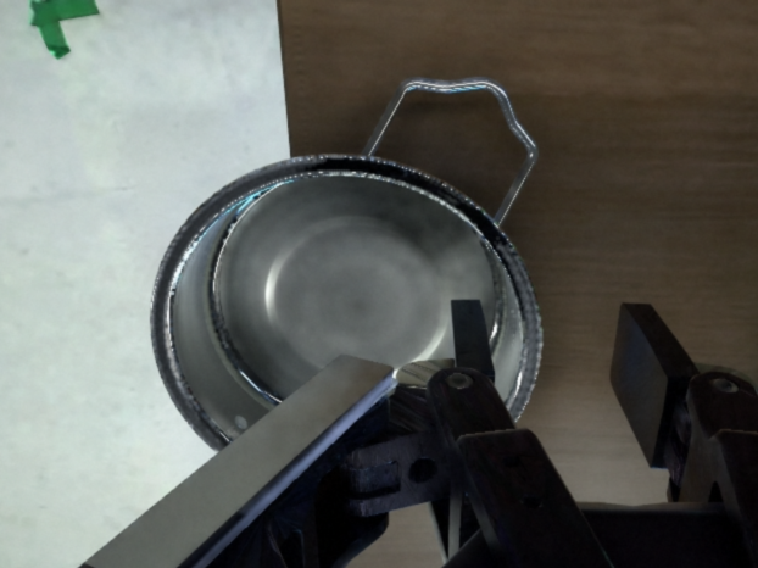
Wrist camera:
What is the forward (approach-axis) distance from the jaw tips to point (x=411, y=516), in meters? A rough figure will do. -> 0.04 meters
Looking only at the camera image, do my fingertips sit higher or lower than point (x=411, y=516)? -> higher
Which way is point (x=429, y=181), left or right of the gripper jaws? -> left
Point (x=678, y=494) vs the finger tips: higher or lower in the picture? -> lower
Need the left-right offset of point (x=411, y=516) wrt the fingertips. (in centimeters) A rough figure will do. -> left 4 centimeters
